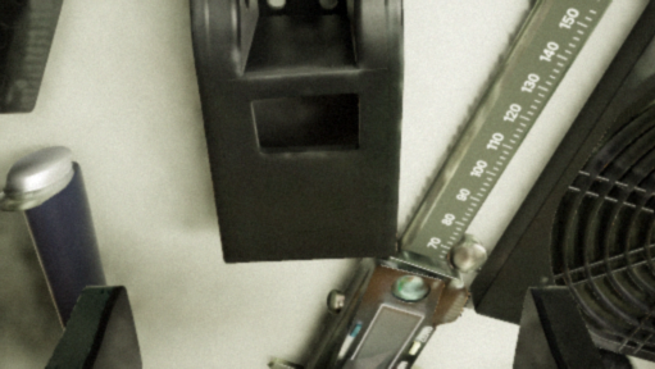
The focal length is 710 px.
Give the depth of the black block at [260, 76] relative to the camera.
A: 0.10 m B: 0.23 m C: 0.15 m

C

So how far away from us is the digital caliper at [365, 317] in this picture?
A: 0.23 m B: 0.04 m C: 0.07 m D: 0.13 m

A

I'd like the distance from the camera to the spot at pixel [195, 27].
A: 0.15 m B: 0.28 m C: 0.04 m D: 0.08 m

A

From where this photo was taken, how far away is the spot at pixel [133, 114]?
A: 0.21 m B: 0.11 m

A

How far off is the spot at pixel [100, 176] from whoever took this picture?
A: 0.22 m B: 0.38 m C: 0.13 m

A

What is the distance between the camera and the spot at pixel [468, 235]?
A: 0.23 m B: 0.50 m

A

